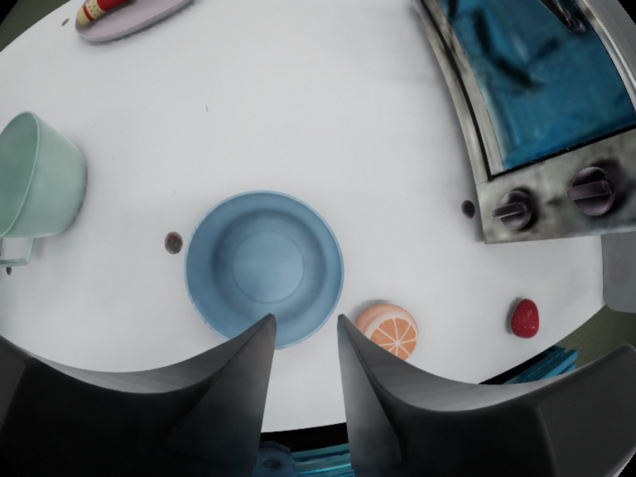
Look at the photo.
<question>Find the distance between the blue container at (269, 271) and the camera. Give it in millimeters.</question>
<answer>Approximately 220 millimeters.</answer>
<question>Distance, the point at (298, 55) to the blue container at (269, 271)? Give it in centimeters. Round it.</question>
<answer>Straight line: 23 centimeters.</answer>
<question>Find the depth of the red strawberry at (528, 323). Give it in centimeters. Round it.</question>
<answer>Somewhere near 22 centimeters.</answer>
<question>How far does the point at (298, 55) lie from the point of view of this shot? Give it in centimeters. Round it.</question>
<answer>24 centimeters.</answer>
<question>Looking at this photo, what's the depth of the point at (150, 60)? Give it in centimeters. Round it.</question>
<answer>Approximately 22 centimeters.</answer>
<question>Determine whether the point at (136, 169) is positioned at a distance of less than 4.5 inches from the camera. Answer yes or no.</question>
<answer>no</answer>
